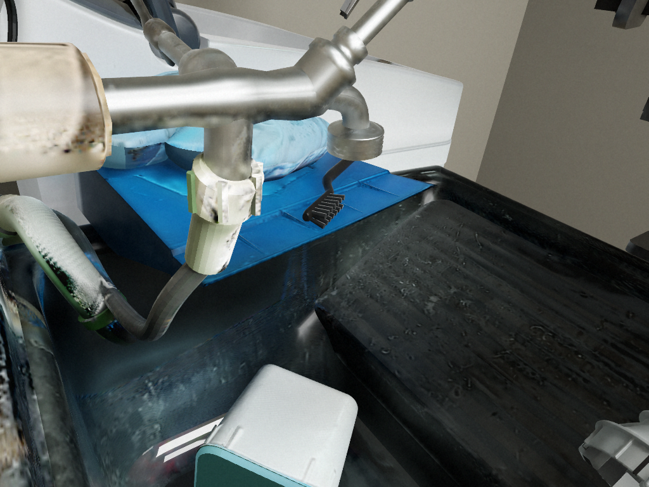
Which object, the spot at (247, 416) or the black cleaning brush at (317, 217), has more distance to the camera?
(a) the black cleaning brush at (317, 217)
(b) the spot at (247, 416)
(b) the spot at (247, 416)
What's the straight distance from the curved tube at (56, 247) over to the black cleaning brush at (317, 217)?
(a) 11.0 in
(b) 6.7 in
(b) 6.7 in
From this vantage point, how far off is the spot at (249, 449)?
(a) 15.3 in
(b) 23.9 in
(a) 15.3 in
